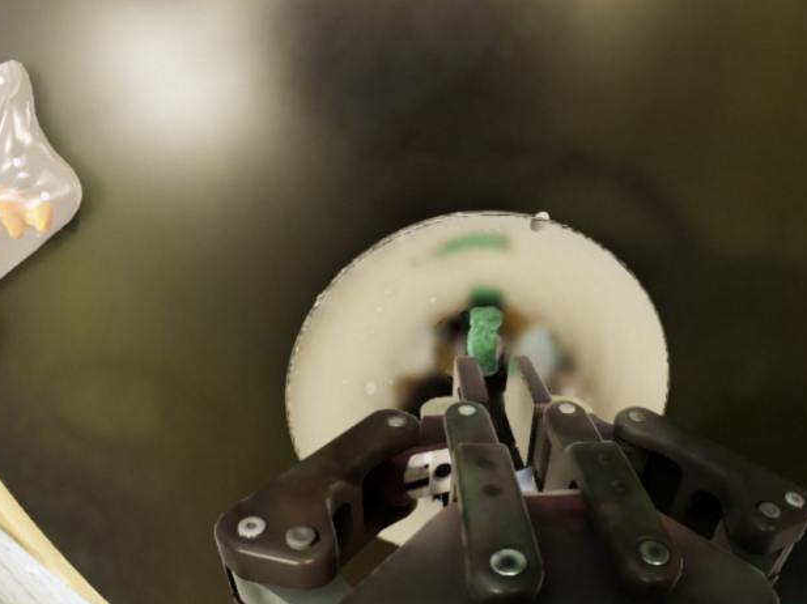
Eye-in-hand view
Query: Check whether pixel (347, 217) lies right of the TCP. True or false?
Result: False.
Query: Where is pixel (743, 20) left-right relative to the gripper fingers, and how far?
Result: 0.116 m right.
Query: Fingertips to the green sweet @ (484, 322): how far?
Result: 0.027 m.
Query: Q: Based on the wrist camera image, which vertical direction must the end effector shift to point directly at pixel (743, 20)?
Result: Up.
Query: Is the gripper going to be short of pixel (347, 217) even after moving 0.06 m in the direction it points? True or false?
Result: False.
